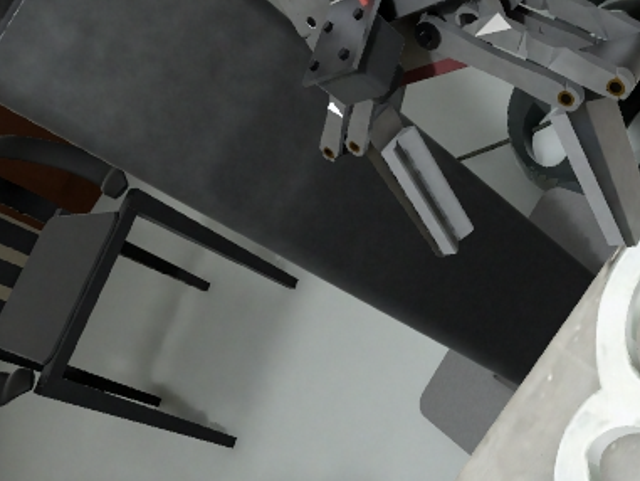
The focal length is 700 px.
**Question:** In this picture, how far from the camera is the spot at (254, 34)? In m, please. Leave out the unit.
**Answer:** 0.52

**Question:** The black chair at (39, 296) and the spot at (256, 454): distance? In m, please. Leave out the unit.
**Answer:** 0.54

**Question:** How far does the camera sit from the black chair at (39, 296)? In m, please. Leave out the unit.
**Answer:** 1.51

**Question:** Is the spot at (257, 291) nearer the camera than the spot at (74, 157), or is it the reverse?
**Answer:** spot at (74, 157)

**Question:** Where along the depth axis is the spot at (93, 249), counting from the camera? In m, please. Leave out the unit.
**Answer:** 1.39

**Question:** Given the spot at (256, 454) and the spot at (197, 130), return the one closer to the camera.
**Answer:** spot at (197, 130)

